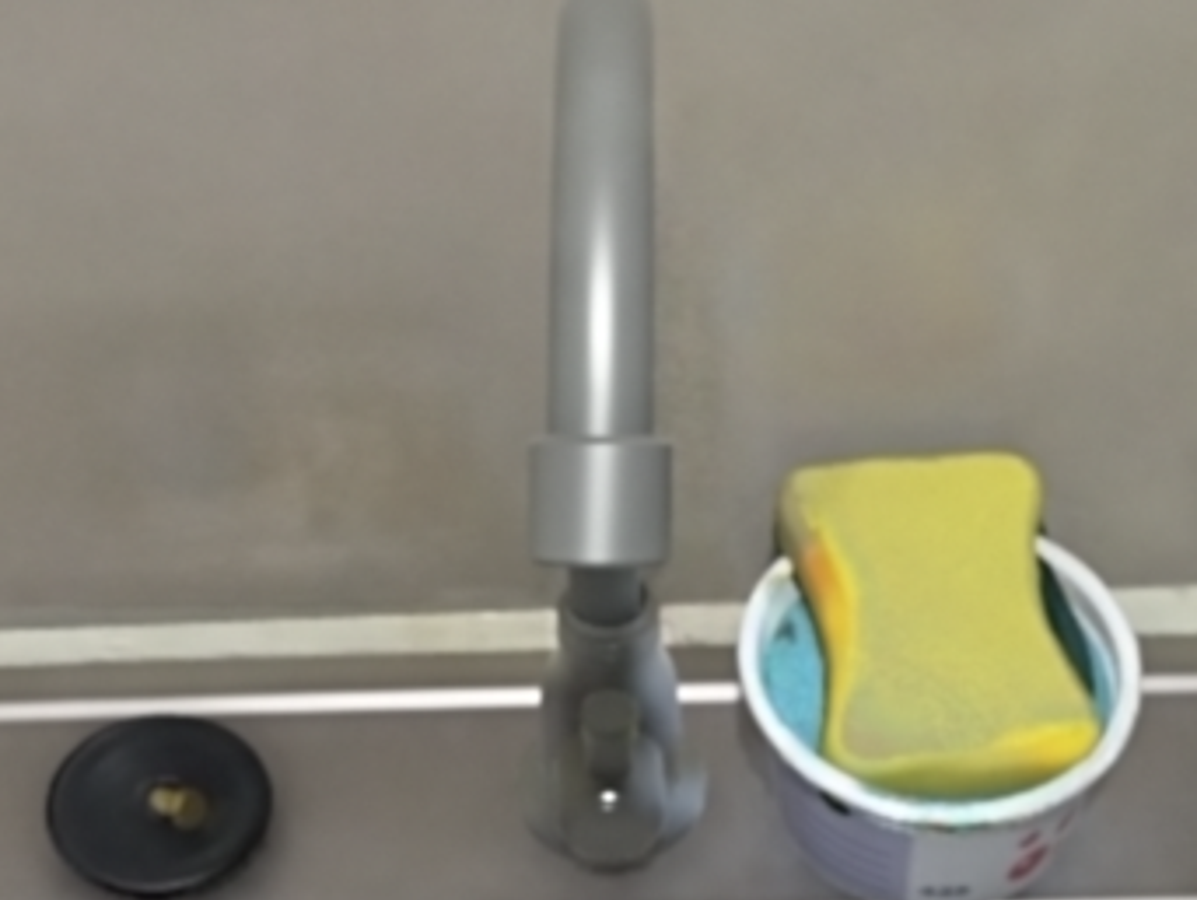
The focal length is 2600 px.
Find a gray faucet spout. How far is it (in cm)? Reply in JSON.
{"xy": [617, 492], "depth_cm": 42.2}
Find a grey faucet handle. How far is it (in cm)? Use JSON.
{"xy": [596, 796], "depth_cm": 63.1}
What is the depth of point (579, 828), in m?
0.635
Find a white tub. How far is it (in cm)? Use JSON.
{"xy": [974, 845], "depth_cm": 62.8}
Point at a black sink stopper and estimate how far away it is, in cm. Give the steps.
Pixel: (215, 810)
Edges: (45, 803), (273, 803)
Apparent size = 273 − 45 = 228 px
Actual size ≈ 5.8 cm
Depth = focal length × actual size ÷ apparent size = 2600 × 5.8 ÷ 228 = 66.1 cm
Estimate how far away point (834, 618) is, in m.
0.631
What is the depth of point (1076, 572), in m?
0.663
